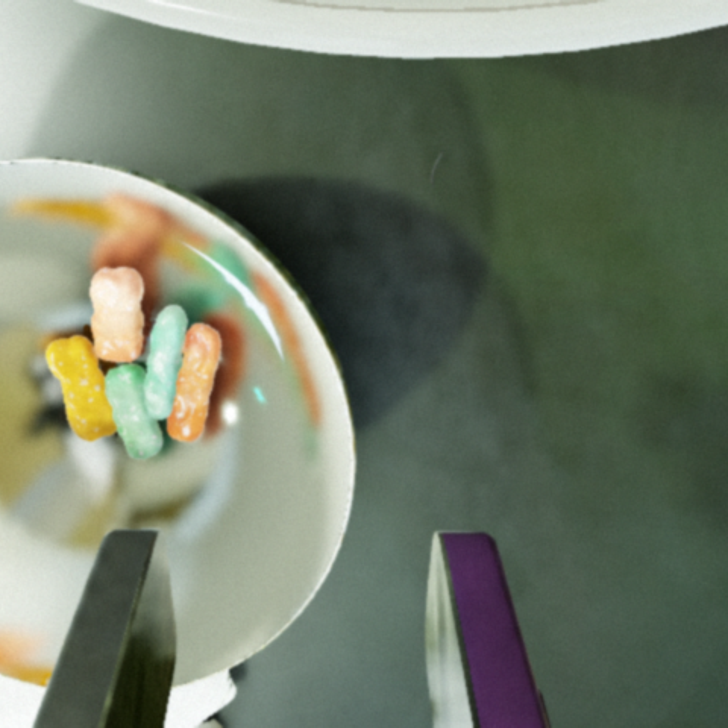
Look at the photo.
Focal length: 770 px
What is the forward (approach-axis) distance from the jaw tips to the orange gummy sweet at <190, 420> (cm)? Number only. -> 10.9
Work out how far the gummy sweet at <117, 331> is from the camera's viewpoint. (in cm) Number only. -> 20.7
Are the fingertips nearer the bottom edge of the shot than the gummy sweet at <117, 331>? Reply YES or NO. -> YES
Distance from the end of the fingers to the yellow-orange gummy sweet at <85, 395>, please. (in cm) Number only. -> 13.4
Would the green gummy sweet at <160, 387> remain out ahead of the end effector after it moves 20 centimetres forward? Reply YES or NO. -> NO
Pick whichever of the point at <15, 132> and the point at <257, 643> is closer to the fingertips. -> point at <257, 643>
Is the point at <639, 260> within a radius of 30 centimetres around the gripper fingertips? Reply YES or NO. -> YES
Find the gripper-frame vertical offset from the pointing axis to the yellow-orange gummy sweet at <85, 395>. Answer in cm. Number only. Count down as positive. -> 3.9
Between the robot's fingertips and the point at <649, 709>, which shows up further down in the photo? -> the point at <649, 709>
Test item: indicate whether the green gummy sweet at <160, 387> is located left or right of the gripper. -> left
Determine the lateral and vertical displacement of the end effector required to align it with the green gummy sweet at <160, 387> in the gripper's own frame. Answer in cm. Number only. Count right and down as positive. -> (-4.2, 3.6)
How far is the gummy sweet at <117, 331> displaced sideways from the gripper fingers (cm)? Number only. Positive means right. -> -5.3
